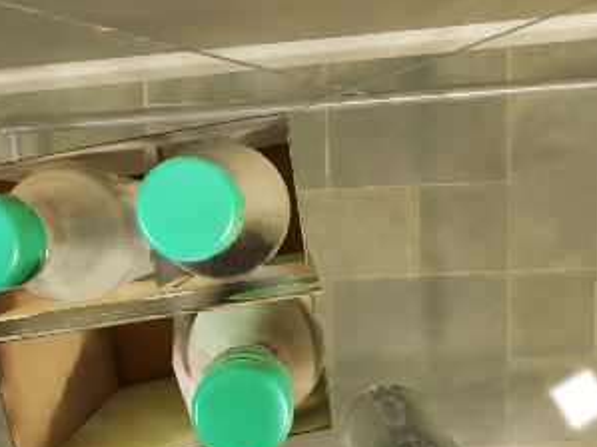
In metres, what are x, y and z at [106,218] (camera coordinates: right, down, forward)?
(-0.063, -0.001, 0.200)

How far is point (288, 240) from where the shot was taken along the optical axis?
0.312 metres

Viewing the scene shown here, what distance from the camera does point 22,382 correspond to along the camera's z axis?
215 mm

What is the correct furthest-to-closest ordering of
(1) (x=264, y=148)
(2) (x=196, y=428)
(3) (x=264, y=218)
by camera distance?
(1) (x=264, y=148) → (3) (x=264, y=218) → (2) (x=196, y=428)

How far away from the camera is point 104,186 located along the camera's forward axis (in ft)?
0.675

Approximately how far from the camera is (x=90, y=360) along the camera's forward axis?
28.0 centimetres

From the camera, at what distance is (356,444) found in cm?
27.1

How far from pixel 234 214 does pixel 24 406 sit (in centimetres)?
12.6

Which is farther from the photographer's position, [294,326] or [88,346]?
[88,346]

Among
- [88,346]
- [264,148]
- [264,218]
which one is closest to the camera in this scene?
[264,218]

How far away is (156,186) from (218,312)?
0.070 meters

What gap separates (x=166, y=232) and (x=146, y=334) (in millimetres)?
182

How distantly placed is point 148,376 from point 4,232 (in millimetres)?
185

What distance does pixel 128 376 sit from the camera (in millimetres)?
312

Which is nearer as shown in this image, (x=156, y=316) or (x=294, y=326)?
(x=156, y=316)

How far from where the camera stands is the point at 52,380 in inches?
9.38

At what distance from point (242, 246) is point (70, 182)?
6.0 centimetres

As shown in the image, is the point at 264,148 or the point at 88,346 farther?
the point at 264,148

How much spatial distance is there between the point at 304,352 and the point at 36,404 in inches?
4.11

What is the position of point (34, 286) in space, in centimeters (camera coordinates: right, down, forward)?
(-8.7, 2.1, 19.9)

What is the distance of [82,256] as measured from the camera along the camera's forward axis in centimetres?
19.1

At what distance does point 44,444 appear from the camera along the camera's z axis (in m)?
0.220

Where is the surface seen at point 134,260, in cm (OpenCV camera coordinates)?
(-5.8, 1.3, 21.5)
